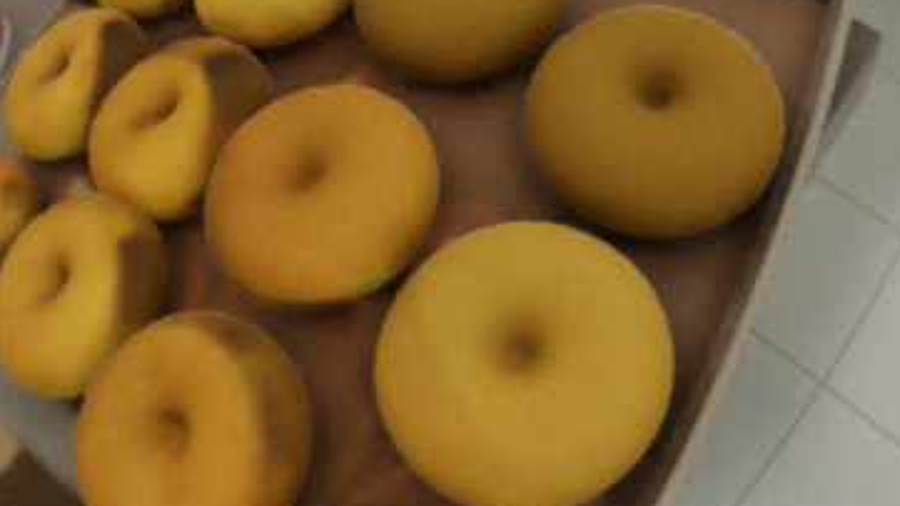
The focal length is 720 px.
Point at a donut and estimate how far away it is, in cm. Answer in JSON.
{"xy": [337, 200], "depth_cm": 22.9}
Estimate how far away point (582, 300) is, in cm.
18.9
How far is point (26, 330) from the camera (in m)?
0.266
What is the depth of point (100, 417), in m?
0.236
